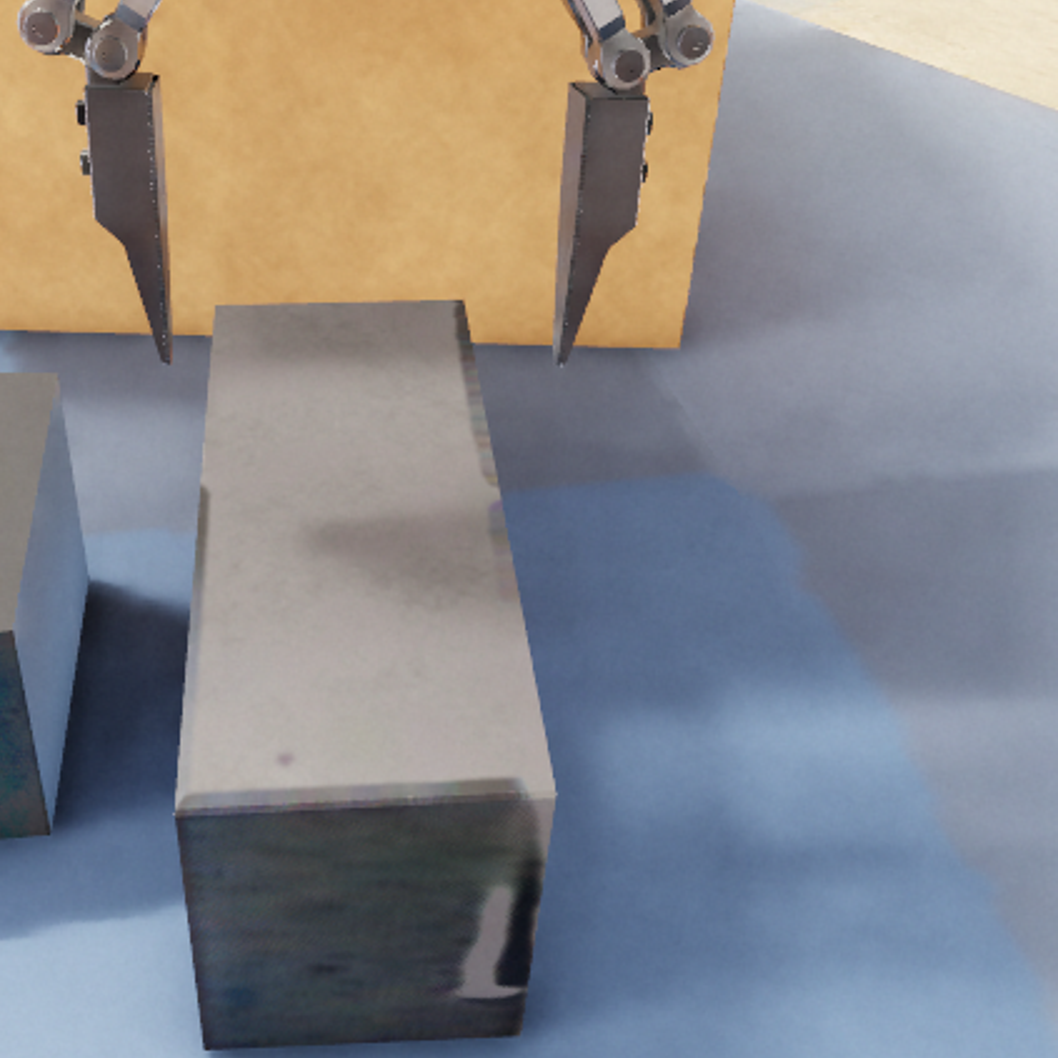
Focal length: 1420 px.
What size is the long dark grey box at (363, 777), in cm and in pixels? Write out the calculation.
True size ~ 19.9 cm
Endpoints: (343, 303), (375, 1042)
Size in pixels = sqrt((375 - 343)**2 + (1042 - 303)**2) = 740 px
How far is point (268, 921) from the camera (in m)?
0.303
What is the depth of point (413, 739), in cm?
29.1
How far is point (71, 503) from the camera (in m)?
0.430
